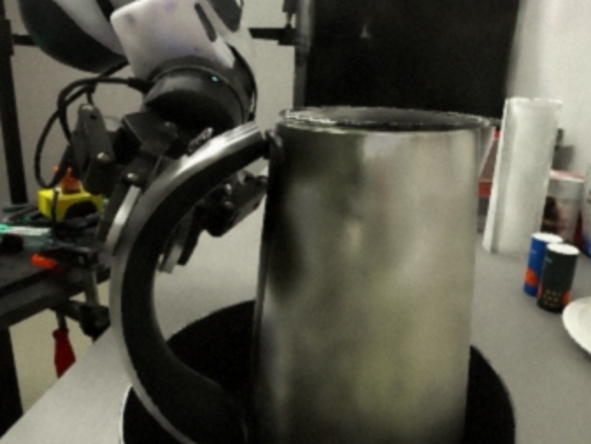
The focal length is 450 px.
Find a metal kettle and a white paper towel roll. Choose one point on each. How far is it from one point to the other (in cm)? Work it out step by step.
Metal kettle: at (360, 320), depth ≈ 21.8 cm
White paper towel roll: at (518, 171), depth ≈ 77.7 cm
Gap across the image ≈ 31.4 cm
Depth gap = 77.7 − 21.8 = 55.9 cm
Total distance = √(gap across the image² + depth gap²) = √(31.4² + 55.9²) = 64.1 cm
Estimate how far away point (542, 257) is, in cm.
64.3
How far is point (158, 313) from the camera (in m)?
0.562
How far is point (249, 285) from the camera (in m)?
0.649
